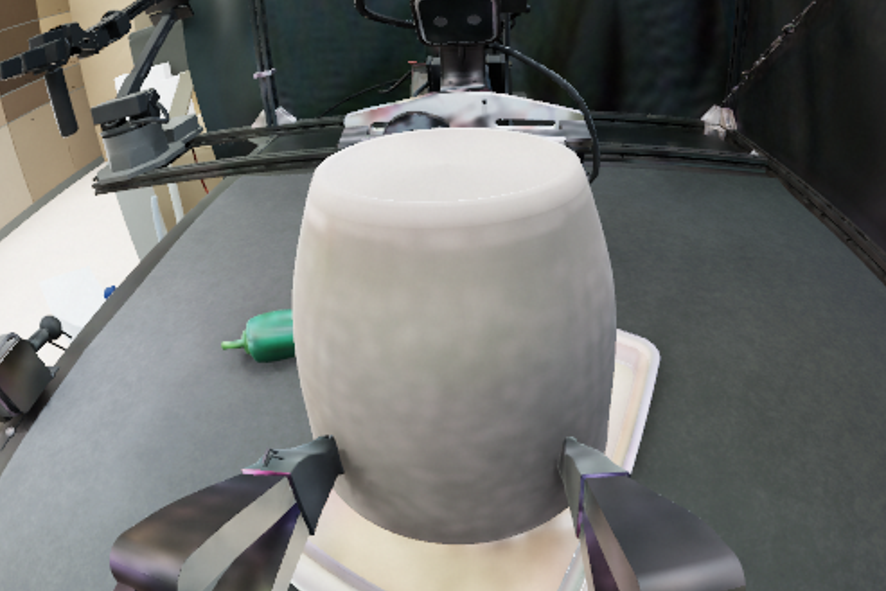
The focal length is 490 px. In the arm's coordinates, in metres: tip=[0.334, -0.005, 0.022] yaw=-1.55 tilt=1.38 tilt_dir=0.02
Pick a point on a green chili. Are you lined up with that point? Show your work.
Green chili: at (272, 333)
Spot straight below the gripper: (459, 553)
Offset right in the image ≈ -0.119 m
Offset up in the image ≈ 0.127 m
Image right, in the arm's axes = (cos(yaw), sin(yaw)) = (cos(-1.55), sin(-1.55)) = (0.021, -1.000)
Image up, in the arm's axes = (-sin(yaw), cos(yaw)) = (1.000, 0.021)
Move = offset right × image right + offset up × image up = -0.119 × (0.021, -1.000) + 0.127 × (1.000, 0.021) = (0.125, 0.122) m
Target = tip + move = (0.334, -0.005) + (0.125, 0.122) = (0.459, 0.117) m
Length of the move = √(0.125² + 0.122²) = 0.175 m
Lined up (within 0.02 m)? 0.175 ≥ 0.02, so no
